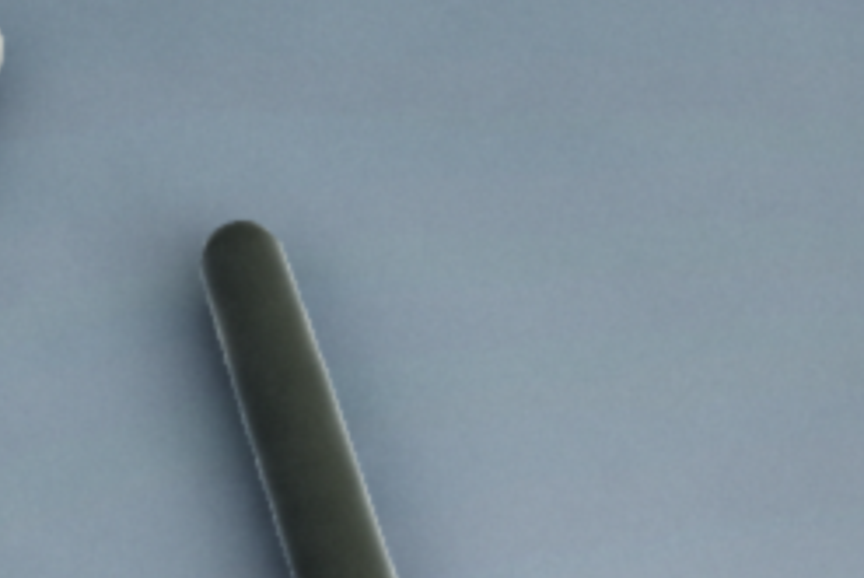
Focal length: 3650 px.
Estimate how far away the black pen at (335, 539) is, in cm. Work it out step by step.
True size ≈ 1.0 cm
Endpoints: (287, 556), (377, 526)
Apparent size = √((377 - 287)² + (556 - 526)²) = 95 px
Depth = focal length × true size / apparent size = 3650 × 1.0 / 95 = 38.4 cm
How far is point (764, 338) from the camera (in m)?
0.431
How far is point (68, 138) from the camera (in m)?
0.455
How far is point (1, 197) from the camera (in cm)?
44.7
